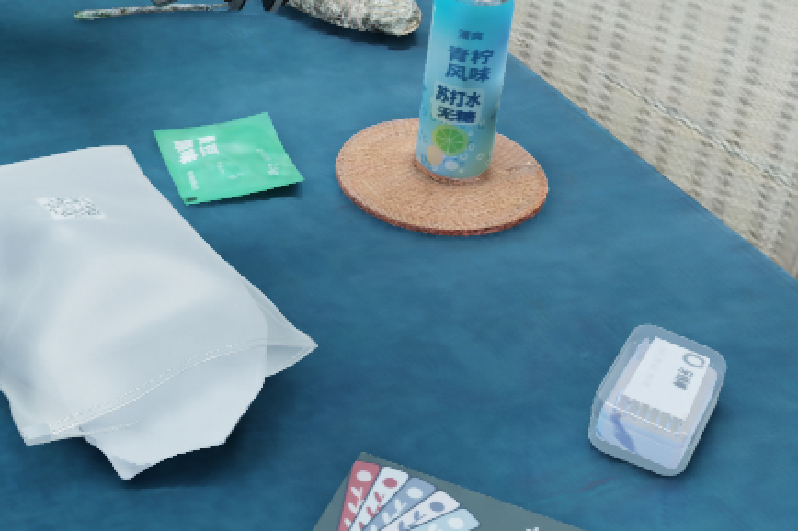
Input: I'd like the distance from the camera to the blue drink can seen at (464,10). Use a full sentence.
Output: The distance between the lens and the blue drink can seen at (464,10) is 106 centimetres.
Input: What is the depth value of the round woven coaster seen at (420,199)? Use a full sentence.
Output: The camera's distance to the round woven coaster seen at (420,199) comes out to 110 centimetres.
Input: For a two-finger grasp, how wide is the clear plastic case seen at (655,355)? Use a full sentence.
Output: A grasp on the clear plastic case seen at (655,355) requires a jaw opening of about 6 centimetres.
